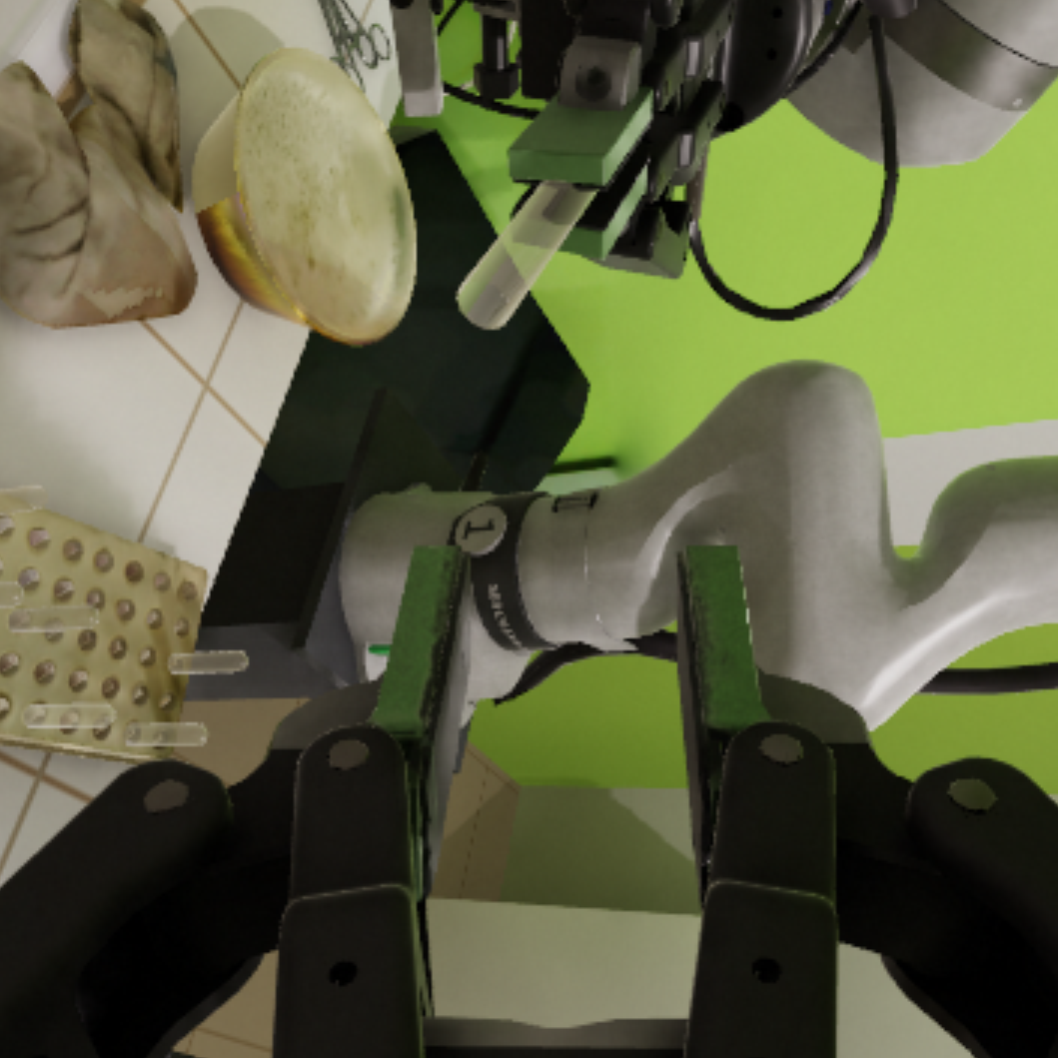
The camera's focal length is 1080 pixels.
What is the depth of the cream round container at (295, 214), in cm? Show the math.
Actual span ≈ 18.2 cm
Opposite edges: (243, 84), (372, 341)
Span in pixels = √((372 - 243)² + (341 - 84)²) = 288 px
Depth = focal length · actual span / span in pixels = 1080 · 18.2 / 288 = 68.2 cm
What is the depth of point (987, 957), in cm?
12.0
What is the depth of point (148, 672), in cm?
59.8
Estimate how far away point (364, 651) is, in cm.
81.1
